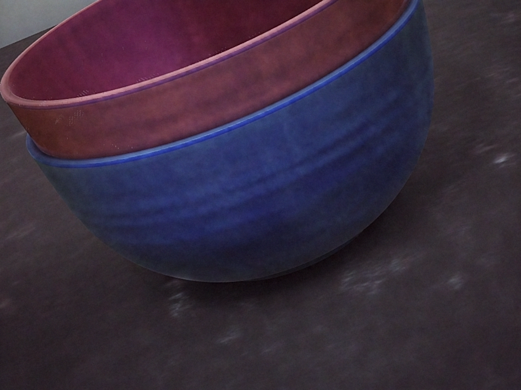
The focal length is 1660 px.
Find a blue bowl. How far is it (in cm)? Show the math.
Pixel: (299, 194)
Opposite edges: (87, 228), (432, 107)
Span in the image = √((432 − 87)² + (228 − 107)²) = 366 px
True span ≈ 12.3 cm
Distance from the camera = focal length × true span / span in the image = 1660 × 12.3 / 366 = 55.8 cm
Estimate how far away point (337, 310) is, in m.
0.539
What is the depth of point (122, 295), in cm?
61.8
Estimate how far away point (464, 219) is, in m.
0.564
